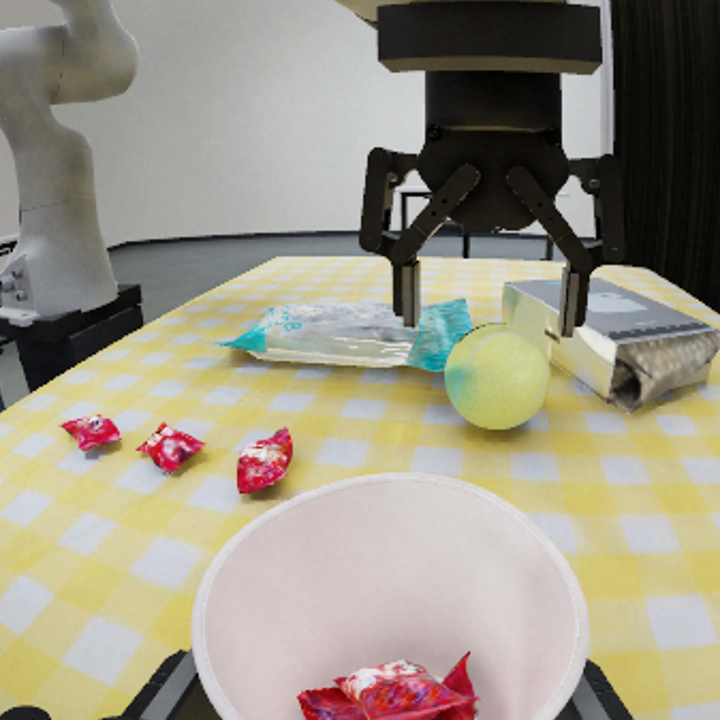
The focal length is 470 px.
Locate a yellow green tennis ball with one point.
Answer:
(503, 374)

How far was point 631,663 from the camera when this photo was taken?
0.412ft

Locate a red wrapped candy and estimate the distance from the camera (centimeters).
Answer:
[374,689], 10.7 centimeters

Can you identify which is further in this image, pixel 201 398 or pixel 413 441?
pixel 201 398

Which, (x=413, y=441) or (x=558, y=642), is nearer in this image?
(x=558, y=642)

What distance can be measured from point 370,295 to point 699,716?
551 mm

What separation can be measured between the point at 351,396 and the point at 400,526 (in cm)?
22.4

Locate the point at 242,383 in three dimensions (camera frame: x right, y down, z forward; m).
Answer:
(-0.094, 0.019, 0.369)

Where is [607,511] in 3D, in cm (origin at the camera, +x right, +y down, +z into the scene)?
(12.2, 7.7, 20.4)

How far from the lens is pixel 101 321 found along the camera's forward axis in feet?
1.850

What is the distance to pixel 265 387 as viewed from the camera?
36.1 cm

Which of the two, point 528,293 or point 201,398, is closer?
point 201,398

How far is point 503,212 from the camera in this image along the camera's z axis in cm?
23.3

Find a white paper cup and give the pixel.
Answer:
[494, 573]

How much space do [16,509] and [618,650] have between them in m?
0.306

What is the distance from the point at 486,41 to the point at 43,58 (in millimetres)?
559

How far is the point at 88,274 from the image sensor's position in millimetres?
535

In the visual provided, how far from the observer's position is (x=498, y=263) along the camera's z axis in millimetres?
772

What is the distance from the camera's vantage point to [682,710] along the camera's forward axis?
10.1 centimetres

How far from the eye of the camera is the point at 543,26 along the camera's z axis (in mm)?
140
